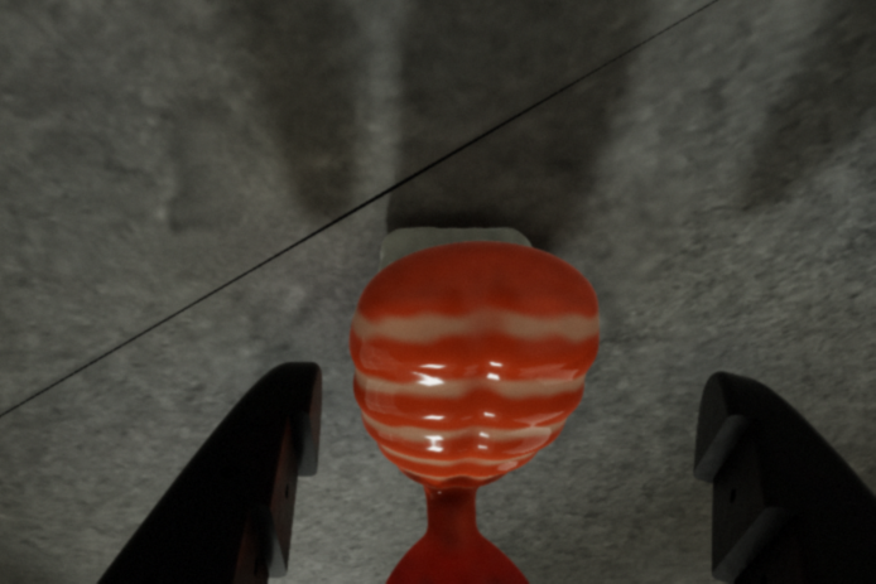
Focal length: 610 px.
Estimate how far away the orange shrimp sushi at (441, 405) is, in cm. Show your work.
Actual size ≈ 2.0 cm
Endpoints: (358, 405), (577, 405)
Size in pixels = 577 - 358 = 219 px
Distance from the camera = focal length · actual size / size in pixels = 610 · 2.0 / 219 = 5.6 cm
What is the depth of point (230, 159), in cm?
6.4
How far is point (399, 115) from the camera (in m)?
0.061
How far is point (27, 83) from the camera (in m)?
0.058
